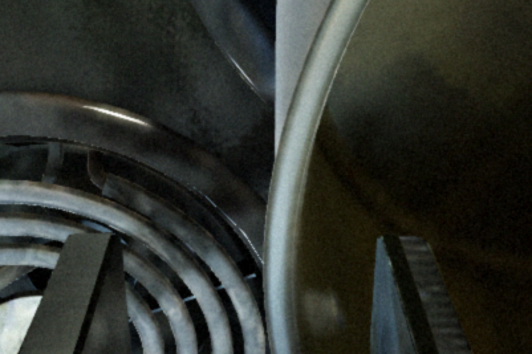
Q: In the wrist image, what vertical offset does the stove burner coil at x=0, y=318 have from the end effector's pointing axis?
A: down: 9.6 centimeters
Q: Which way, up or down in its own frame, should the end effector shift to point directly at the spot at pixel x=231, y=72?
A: down
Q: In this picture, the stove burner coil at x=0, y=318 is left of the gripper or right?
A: left
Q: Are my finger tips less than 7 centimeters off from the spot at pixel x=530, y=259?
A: no
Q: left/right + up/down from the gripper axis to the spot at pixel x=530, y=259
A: right: 8.6 centimeters / down: 6.6 centimeters
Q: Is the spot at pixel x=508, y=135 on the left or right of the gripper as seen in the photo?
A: right
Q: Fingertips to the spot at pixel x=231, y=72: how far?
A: 11.7 centimeters
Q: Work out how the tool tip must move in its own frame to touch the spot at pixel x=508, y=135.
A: right: 7.2 centimeters / down: 2.3 centimeters / forward: 10.0 centimeters
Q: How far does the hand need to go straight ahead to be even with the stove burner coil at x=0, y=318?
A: 10.9 centimeters
